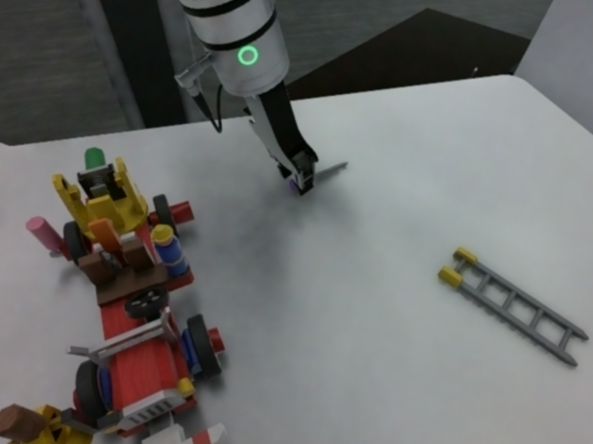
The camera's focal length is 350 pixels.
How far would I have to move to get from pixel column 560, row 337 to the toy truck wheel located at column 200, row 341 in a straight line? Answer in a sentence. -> From pixel column 560, row 337 to the toy truck wheel located at column 200, row 341 it is 29.8 centimeters.
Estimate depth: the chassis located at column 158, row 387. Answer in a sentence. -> The photo places the chassis located at column 158, row 387 at a depth of 21.1 centimeters.
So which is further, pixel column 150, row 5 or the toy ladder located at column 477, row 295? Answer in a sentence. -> Of pixel column 150, row 5 and the toy ladder located at column 477, row 295, the more distant from the viewpoint is pixel column 150, row 5.
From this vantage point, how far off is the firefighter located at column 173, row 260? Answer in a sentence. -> In this image, the depth of the firefighter located at column 173, row 260 is roughly 26.2 centimeters.
